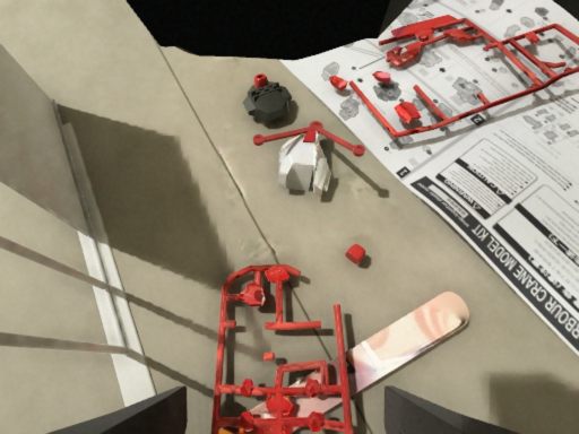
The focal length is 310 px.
Distance from camera: which is greater, point (179, 142) or the nail file at (446, 305)? point (179, 142)
What's the range from the camera to the red parts runner at (282, 405) (cm)? 11.0
Which is nearer to us in this shot, the black torso assembly at (274, 97) or the white panel at (23, 128)? white panel
Could you estimate how far point (230, 170) is from the camera (cm)? 16.5
what is distance of point (65, 411) to the camera
Measure in cm. 11.8
Does point (448, 131) or point (111, 27) sit farther from the camera? point (111, 27)
How far from the camera would you say point (354, 174) is (cm)? 16.4
